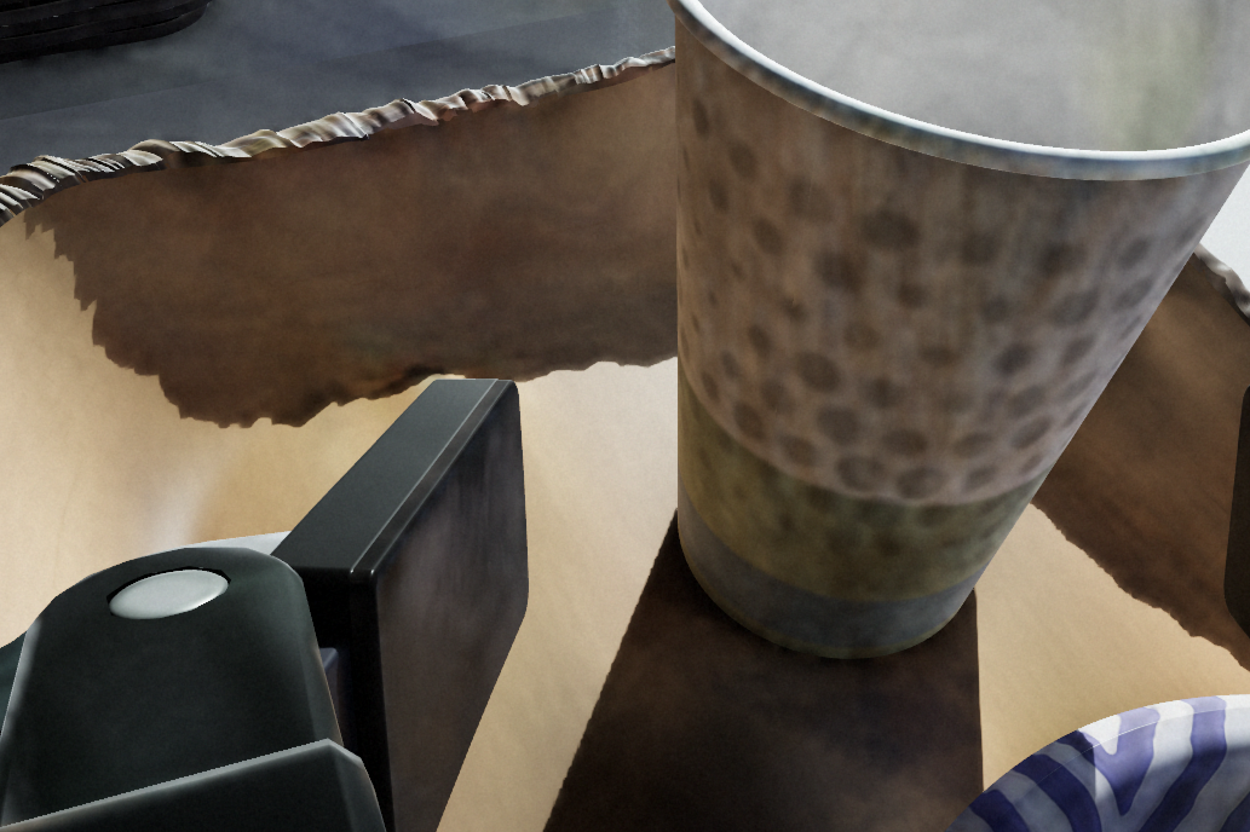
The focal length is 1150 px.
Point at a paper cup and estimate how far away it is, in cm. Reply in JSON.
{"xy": [1014, 220], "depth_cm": 13.0}
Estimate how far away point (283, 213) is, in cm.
24.0
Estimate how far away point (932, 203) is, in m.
0.129
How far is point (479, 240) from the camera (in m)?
0.261
